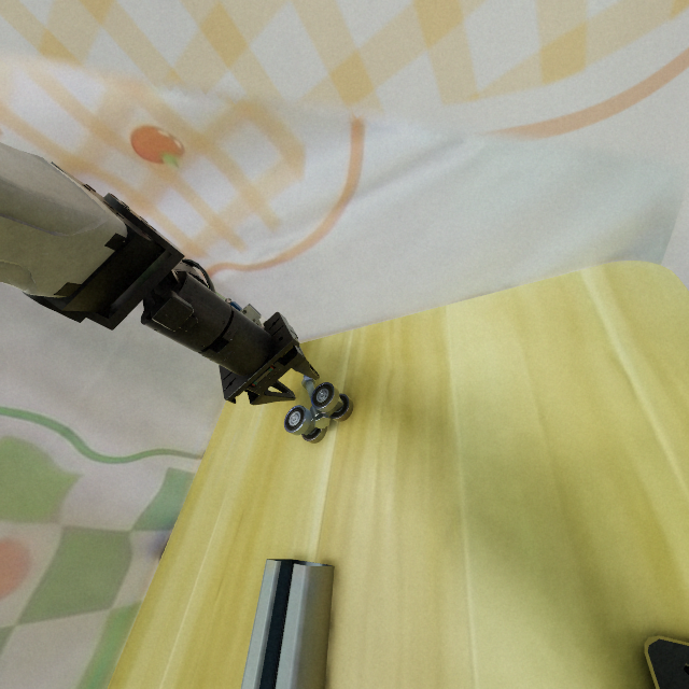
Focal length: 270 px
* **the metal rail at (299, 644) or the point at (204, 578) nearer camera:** metal rail at (299, 644)
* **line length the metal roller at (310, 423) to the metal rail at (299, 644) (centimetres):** 18.5
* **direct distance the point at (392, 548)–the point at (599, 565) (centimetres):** 14.6
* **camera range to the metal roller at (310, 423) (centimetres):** 33.6
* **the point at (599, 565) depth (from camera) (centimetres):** 17.5
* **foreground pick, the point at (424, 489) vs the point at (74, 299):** point at (74, 299)
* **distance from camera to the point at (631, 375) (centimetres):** 21.8
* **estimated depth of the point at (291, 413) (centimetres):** 34.0
